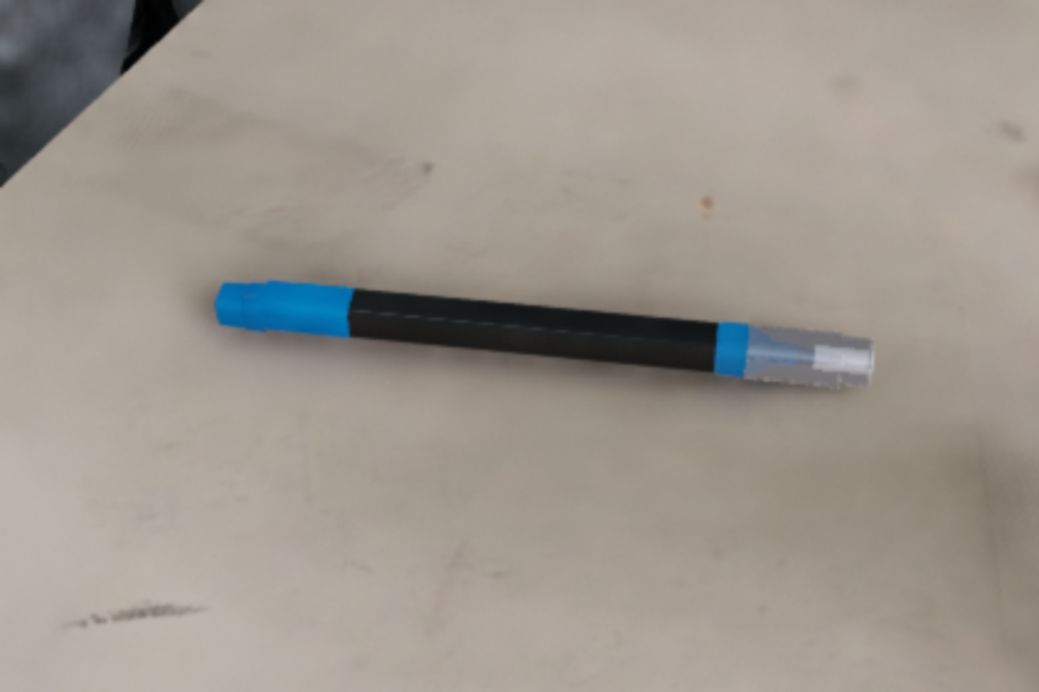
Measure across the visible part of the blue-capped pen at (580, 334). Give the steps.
Actual size ~ 14.1 cm
Opposite edges: (261, 304), (873, 362)
Size in the image = sqrt((873 - 261)**2 + (362 - 304)**2) = 615 px
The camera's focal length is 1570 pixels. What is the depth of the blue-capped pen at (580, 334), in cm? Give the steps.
Depth = focal length * actual size / size in the image = 1570 * 14.1 / 615 = 36.0 cm
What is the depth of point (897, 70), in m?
0.447
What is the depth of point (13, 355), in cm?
37.1
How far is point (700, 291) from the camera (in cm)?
38.3
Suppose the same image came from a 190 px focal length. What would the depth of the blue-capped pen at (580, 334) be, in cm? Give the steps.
Depth = focal length * actual size / size in the image = 190 * 14.1 / 615 = 4.4 cm
